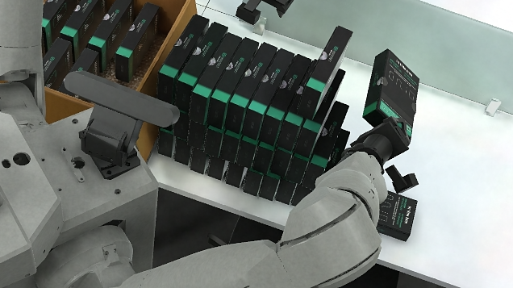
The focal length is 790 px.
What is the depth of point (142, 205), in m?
1.25
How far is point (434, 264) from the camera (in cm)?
197.4
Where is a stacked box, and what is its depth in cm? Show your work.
Location: (338, 45)
Edge pixels: (301, 116), (346, 29)
Apparent span = sqrt((346 - 301)^2 + (116 - 29)^2) = 98 px
Actual span ≈ 22.4 cm
Depth = focal length * actual span / apparent span = 790 * 22.4 / 98 = 180.6 cm
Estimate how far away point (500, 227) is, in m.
2.08
